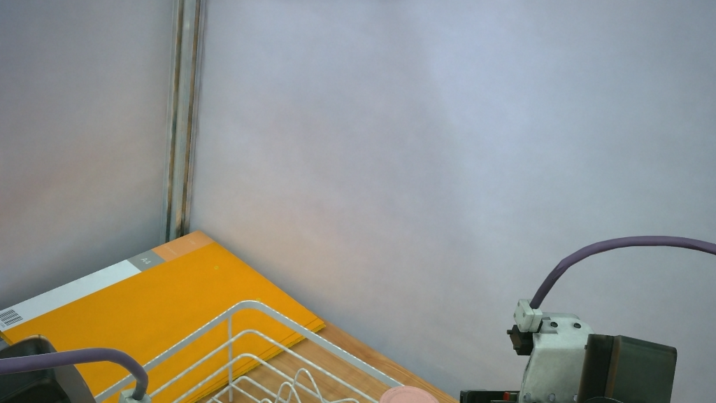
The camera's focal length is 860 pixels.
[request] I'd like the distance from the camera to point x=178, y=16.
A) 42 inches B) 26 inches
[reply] A)
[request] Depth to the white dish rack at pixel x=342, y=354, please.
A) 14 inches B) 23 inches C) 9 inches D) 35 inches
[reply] D)
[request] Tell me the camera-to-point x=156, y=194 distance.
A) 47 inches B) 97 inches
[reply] A)
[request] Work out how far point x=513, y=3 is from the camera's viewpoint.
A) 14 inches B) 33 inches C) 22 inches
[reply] B)
